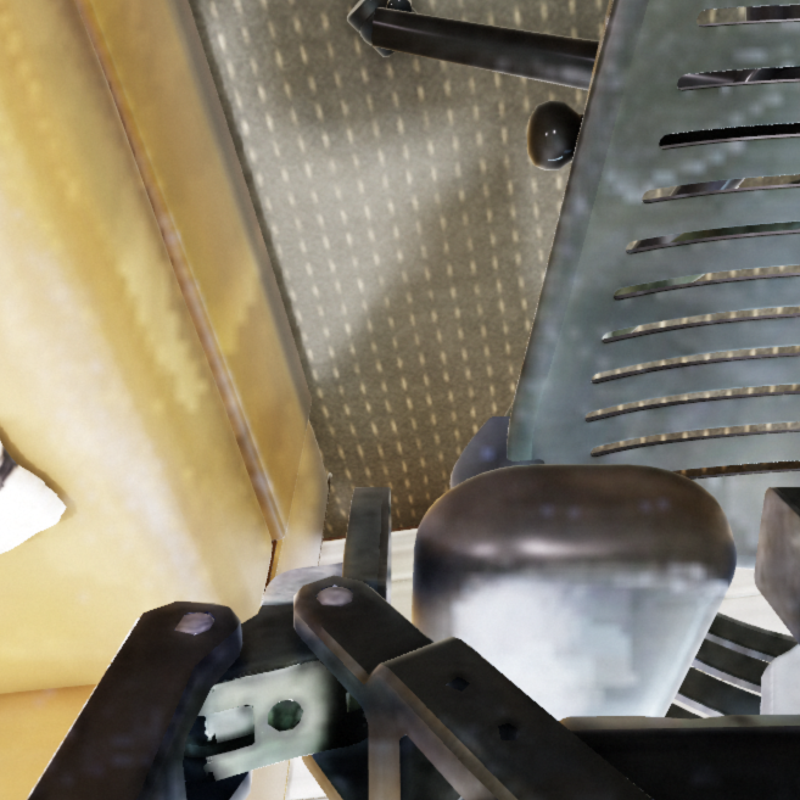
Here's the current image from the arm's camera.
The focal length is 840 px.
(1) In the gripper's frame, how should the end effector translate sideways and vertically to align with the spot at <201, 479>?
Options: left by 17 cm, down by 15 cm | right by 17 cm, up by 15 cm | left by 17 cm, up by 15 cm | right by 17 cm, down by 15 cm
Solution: left by 17 cm, down by 15 cm
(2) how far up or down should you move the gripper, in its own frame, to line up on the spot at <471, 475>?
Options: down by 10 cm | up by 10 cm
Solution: down by 10 cm
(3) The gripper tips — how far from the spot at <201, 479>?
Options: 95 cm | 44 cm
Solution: 44 cm
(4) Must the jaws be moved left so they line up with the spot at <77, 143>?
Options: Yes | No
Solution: Yes
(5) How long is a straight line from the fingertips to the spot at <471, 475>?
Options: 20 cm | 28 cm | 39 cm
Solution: 28 cm
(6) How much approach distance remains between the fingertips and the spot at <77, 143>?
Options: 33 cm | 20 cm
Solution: 33 cm
